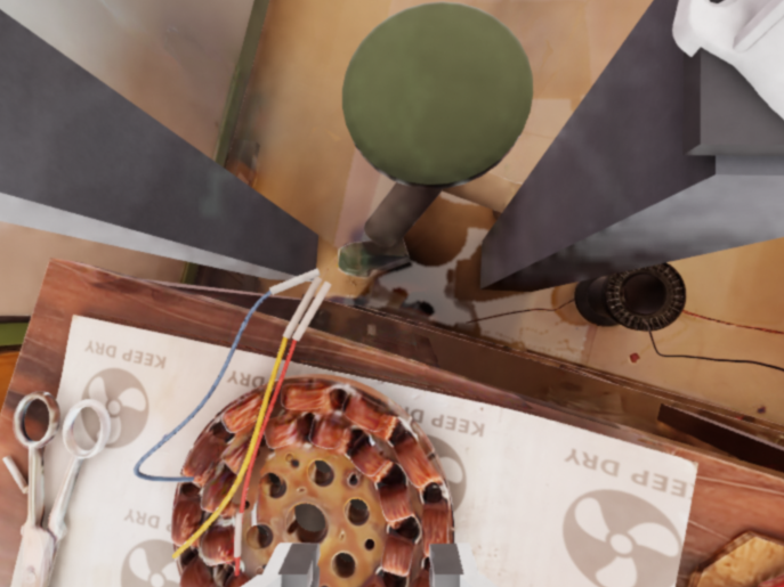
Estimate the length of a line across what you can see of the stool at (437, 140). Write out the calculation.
Real span ~ 25.3 cm
Opposite edges: (351, 138), (515, 143)
Span in the image = sqrt((515 - 351)**2 + (143 - 138)**2) = 164 px
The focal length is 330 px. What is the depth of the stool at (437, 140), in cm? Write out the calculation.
Distance from the camera = focal length * real span / span in the image = 330 * 25.3 / 164 = 50.9 cm
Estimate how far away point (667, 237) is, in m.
0.288
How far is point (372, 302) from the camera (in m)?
0.973
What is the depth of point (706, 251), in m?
0.330
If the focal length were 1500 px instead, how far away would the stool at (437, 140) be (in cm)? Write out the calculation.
Distance from the camera = focal length * real span / span in the image = 1500 * 25.3 / 164 = 231.4 cm
